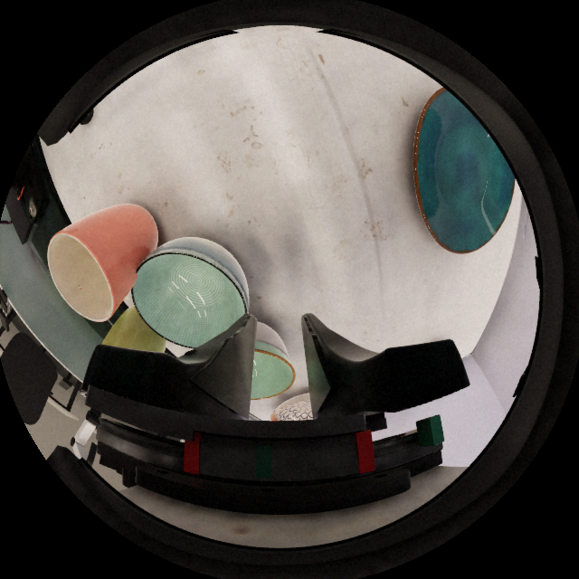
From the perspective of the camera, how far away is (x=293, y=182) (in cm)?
17.4

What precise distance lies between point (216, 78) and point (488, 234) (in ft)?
1.234

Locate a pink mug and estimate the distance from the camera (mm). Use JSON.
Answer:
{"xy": [104, 263], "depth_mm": 95}

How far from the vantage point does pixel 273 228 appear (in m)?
0.200

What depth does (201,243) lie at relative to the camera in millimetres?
153

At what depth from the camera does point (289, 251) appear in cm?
21.7

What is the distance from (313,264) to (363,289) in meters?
0.080

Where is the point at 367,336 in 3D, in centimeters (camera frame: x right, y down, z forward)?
(12.9, 7.7, 31.5)

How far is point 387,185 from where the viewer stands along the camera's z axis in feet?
0.587

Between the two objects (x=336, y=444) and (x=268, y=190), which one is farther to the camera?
(x=268, y=190)

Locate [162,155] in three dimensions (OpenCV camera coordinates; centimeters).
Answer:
(-12.2, -12.9, 14.0)

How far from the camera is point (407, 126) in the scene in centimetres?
13.8

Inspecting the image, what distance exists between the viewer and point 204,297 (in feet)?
0.699

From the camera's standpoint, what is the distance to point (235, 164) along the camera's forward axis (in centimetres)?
15.8

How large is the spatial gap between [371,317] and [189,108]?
0.344m

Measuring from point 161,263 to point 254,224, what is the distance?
0.325 feet

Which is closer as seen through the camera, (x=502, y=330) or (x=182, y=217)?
(x=182, y=217)

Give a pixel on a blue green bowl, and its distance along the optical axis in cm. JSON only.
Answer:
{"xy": [193, 304], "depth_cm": 21.2}

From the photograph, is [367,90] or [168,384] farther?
[367,90]
